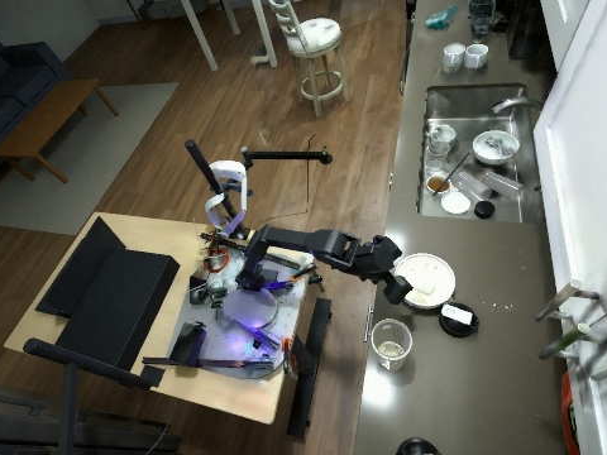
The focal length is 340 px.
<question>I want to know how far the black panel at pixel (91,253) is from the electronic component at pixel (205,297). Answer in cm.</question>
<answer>Approximately 50.2 centimetres</answer>
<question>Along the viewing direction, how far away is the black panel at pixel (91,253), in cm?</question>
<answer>Approximately 133.7 centimetres</answer>
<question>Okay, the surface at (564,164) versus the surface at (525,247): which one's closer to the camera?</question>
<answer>The surface at (564,164)</answer>
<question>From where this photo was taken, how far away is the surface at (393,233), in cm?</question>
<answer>Approximately 117.2 centimetres</answer>
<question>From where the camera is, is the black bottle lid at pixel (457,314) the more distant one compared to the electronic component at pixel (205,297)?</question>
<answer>No</answer>
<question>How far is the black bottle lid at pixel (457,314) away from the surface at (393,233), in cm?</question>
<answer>Approximately 33.7 centimetres</answer>
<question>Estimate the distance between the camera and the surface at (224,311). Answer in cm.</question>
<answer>Approximately 124.0 centimetres</answer>
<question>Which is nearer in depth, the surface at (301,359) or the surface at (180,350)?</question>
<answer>The surface at (180,350)</answer>
